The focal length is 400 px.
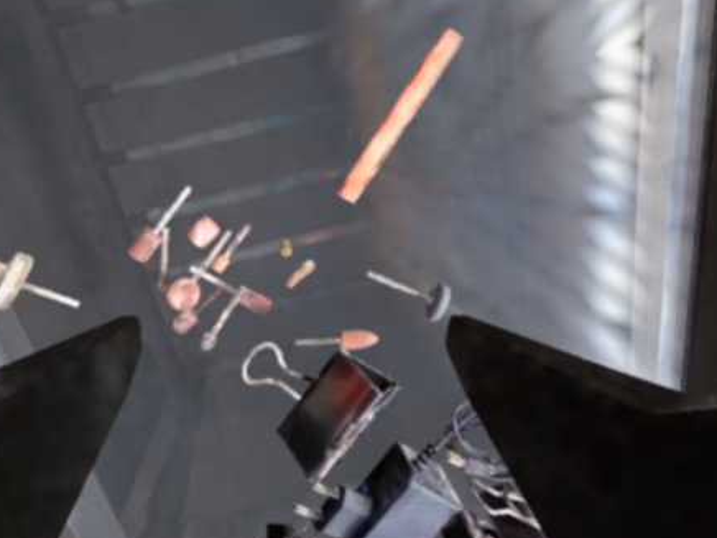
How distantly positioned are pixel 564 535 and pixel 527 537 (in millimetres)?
192

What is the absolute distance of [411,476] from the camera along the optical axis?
0.219 meters

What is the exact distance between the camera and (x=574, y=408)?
3.09 inches

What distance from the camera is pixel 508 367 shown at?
0.093m

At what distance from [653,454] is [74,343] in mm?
103

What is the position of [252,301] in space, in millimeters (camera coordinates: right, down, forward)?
(-55, 16, 184)

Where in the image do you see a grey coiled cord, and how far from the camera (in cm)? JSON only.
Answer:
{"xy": [457, 430], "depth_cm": 23.1}

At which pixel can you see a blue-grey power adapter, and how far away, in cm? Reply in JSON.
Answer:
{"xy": [362, 519], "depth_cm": 22.8}

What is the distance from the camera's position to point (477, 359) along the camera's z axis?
4.07 inches

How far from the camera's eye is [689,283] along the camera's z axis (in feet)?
0.824

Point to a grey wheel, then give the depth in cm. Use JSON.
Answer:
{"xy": [441, 301], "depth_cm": 19.7}

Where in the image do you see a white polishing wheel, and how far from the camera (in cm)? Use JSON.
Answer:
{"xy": [5, 283], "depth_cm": 14.0}

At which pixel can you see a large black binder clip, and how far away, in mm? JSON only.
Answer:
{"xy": [326, 441], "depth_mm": 202}

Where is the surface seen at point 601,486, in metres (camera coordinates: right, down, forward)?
(0.038, 0.036, 0.075)

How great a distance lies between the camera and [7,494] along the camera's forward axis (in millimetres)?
53

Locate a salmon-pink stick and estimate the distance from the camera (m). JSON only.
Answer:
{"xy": [370, 158], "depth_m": 0.178}

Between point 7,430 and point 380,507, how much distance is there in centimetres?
21.1

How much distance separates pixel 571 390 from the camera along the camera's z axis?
7.9cm

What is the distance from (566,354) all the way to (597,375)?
10mm

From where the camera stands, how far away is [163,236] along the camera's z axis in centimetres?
17.0
